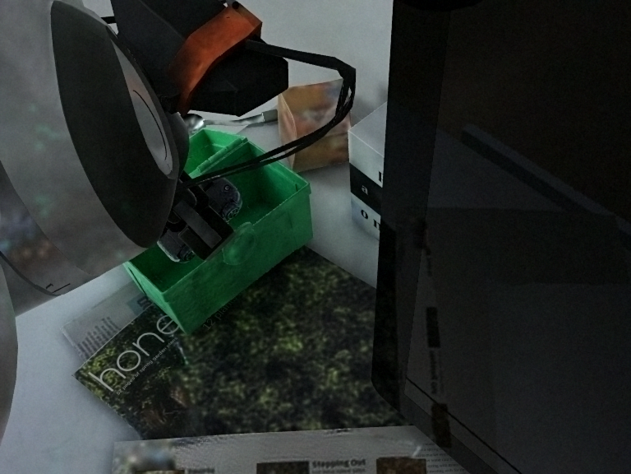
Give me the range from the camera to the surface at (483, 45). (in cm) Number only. 34.2
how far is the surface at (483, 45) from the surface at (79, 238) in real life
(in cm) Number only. 17.3
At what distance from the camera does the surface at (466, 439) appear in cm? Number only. 56.4
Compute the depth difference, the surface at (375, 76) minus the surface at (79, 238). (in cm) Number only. 45.2
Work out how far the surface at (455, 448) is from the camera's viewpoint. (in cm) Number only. 58.3
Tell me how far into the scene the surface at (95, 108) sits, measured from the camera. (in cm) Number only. 35.3
